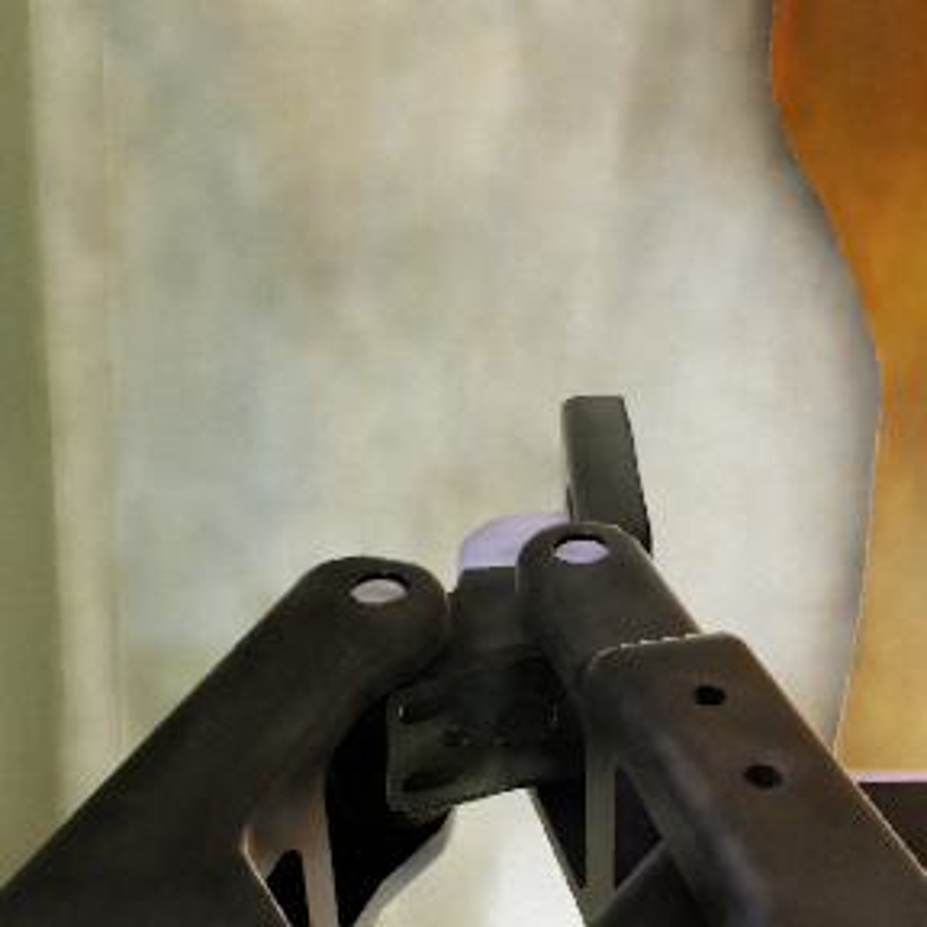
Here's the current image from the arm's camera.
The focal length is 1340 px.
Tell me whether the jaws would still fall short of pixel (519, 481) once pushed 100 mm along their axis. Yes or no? no
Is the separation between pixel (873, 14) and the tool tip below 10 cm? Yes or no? yes
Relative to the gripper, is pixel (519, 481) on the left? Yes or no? yes
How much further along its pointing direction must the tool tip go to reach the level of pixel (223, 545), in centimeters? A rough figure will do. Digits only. 6
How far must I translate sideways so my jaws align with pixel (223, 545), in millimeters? 87 left
